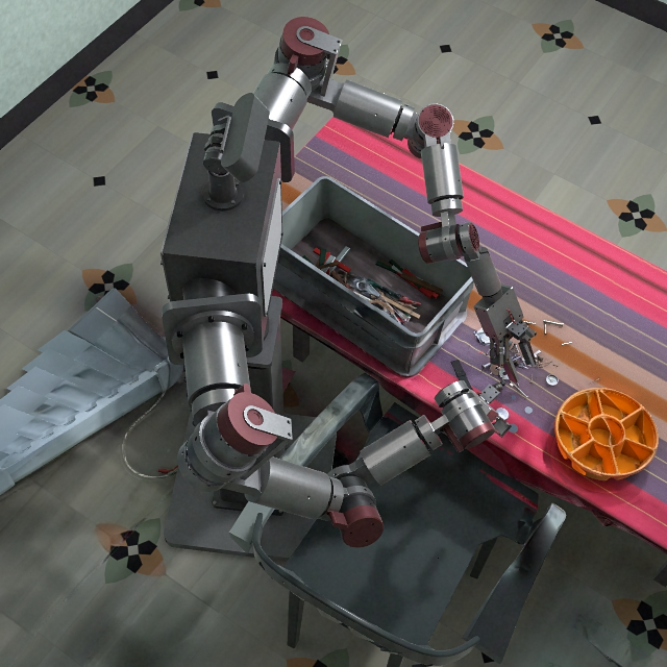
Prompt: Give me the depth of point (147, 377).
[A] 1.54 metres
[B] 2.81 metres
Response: B

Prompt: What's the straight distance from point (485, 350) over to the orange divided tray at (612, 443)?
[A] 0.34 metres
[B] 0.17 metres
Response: A

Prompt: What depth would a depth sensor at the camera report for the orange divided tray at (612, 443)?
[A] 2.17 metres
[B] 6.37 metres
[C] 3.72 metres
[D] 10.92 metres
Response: A

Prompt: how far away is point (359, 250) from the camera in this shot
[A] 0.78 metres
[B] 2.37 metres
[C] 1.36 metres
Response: B

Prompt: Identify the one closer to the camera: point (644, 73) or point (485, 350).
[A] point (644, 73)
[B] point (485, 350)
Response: B

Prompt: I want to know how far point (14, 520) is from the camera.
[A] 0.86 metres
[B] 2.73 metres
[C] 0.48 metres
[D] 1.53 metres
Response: B

